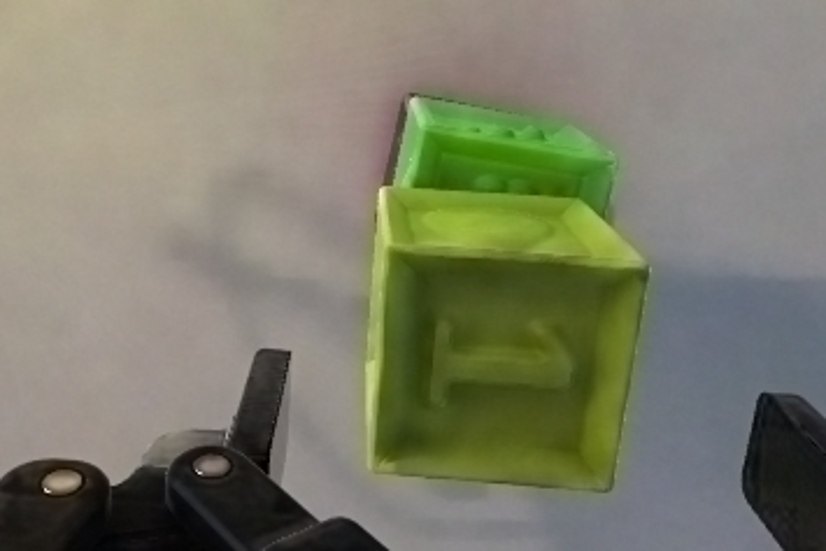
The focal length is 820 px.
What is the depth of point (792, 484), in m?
0.136
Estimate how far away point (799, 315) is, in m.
0.333
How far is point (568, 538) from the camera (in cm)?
36.4
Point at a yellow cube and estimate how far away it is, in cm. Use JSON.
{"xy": [496, 296], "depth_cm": 17.2}
